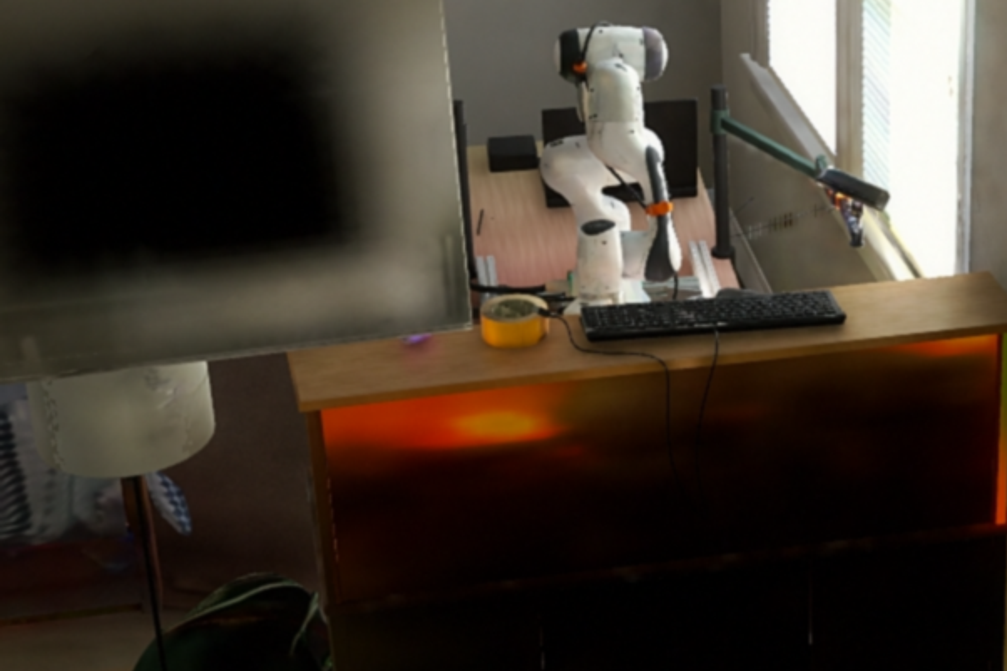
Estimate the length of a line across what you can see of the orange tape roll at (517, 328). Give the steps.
Physical size ≈ 11.7 cm
Edges: (480, 321), (548, 321)
Size in the image = 548 - 480 = 68 px
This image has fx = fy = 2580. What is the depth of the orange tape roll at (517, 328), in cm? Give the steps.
Distance = focal length · physical size / size in the image = 2580 · 11.7 / 68 = 443.9 cm
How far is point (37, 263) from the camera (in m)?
4.088
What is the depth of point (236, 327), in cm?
419.0
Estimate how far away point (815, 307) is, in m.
4.486
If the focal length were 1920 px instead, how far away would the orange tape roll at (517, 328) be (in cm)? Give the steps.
Distance = focal length · physical size / size in the image = 1920 · 11.7 / 68 = 330.4 cm
